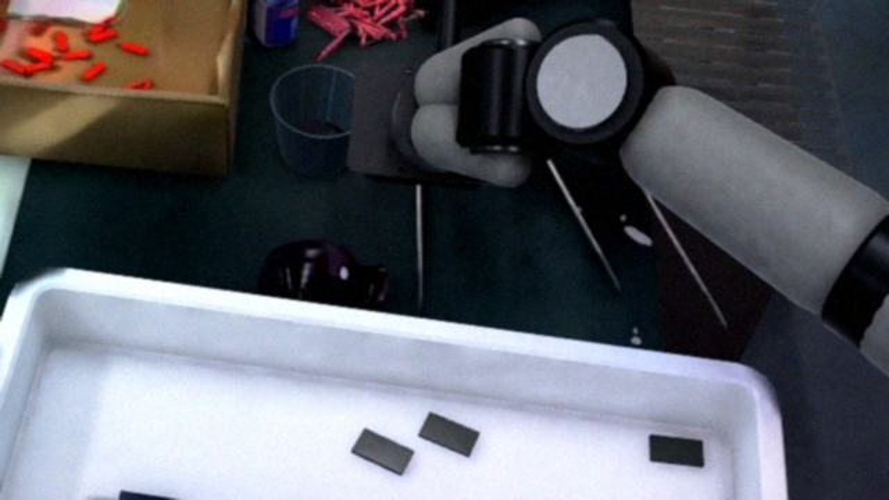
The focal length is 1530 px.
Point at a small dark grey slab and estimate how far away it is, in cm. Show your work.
Location: (397, 457)
Endpoints: (357, 439), (408, 463)
Span in pixels = √((408 − 357)² + (463 − 439)²) = 56 px
Real span ≈ 2.8 cm
Depth = focal length × real span ÷ span in pixels = 1530 × 2.8 ÷ 56 = 76.5 cm
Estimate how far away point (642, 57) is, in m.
0.712
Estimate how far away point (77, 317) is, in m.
0.764
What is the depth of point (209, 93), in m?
1.026
